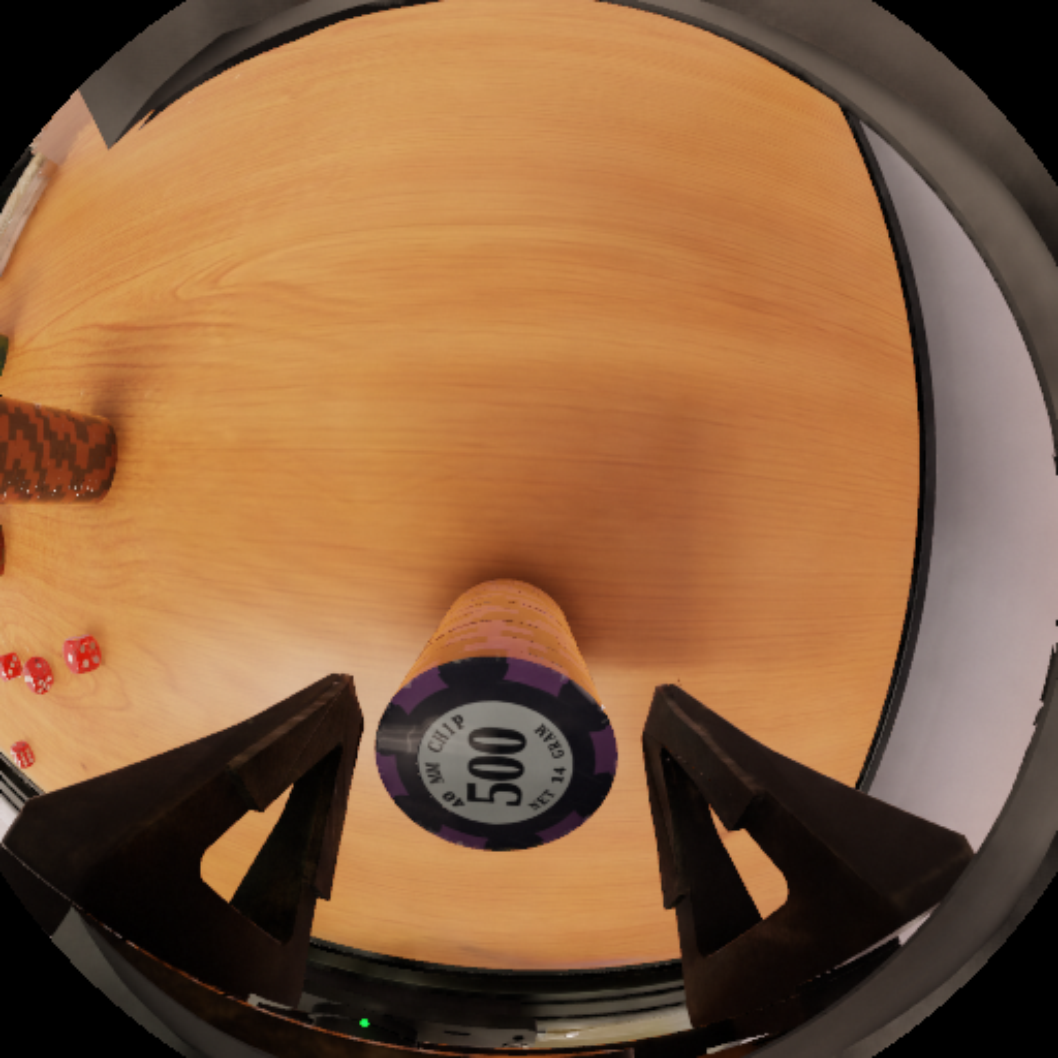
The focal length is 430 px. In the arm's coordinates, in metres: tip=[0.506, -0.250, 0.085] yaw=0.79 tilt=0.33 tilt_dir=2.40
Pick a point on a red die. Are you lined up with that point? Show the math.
Red die: at (79, 660)
Where the gripper would land: (505, 655)
Offset right in the picture ≈ -0.193 m
Offset up in the picture ≈ -0.028 m
Picture right, in the arm's axes = (cos(yaw), sin(yaw)) = (cos(0.79), sin(0.79)) = (0.704, 0.710)
Picture up, in the arm's axes = (-sin(yaw), cos(yaw)) = (-0.710, 0.704)
Move = offset right × picture right + offset up × picture up = -0.193 × (0.704, 0.710) + (-0.028) × (-0.710, 0.704) = (-0.116, -0.157) m
Target = tip + move = (0.506, -0.250) + (-0.116, -0.157) = (0.390, -0.407) m
Distance to move = √((-0.116)² + (-0.157)²) = 0.195 m
Lined up (within 0.02 m)? 0.195 ≥ 0.02, so no
